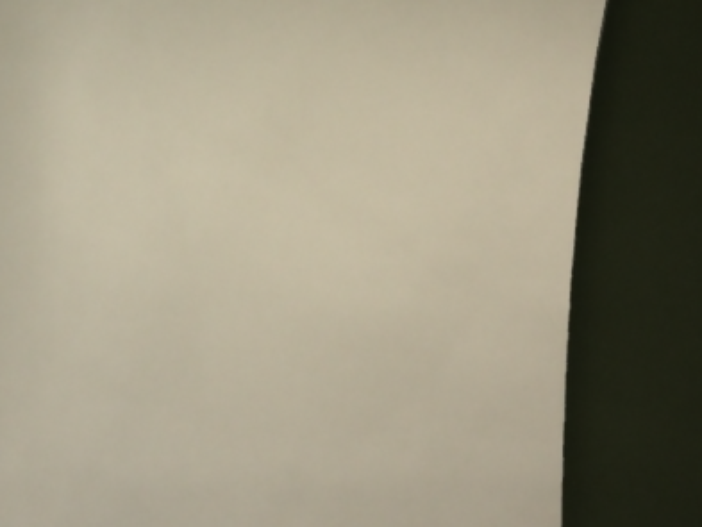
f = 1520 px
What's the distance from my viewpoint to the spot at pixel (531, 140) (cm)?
9.5 cm
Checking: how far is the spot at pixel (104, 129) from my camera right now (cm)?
9.5 cm
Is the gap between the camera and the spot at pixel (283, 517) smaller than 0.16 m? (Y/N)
Y
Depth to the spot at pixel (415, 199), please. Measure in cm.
9.5 cm
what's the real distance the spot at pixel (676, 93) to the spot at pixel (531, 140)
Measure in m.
0.009 m
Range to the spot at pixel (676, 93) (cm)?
9.5 cm
